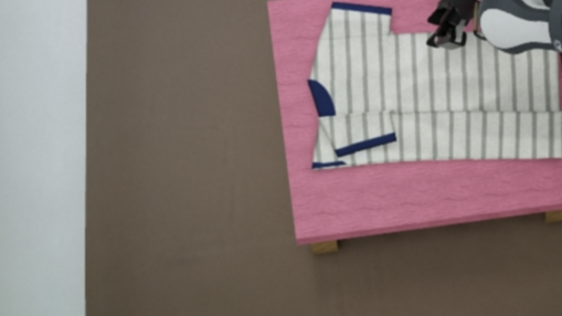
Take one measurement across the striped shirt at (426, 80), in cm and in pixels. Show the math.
Real size ≈ 39.3 cm
Opposite edges: (309, 86), (558, 74)
Apparent size = √((558 − 309)² + (86 − 74)²) = 249 px
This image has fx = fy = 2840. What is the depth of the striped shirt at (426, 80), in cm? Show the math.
Depth = focal length × real size / apparent size = 2840 × 39.3 / 249 = 448.2 cm
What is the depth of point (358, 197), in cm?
437.9
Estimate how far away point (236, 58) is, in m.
4.63
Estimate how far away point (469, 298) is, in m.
4.39
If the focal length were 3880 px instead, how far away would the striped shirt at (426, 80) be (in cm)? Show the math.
Depth = focal length × real size / apparent size = 3880 × 39.3 / 249 = 612.4 cm
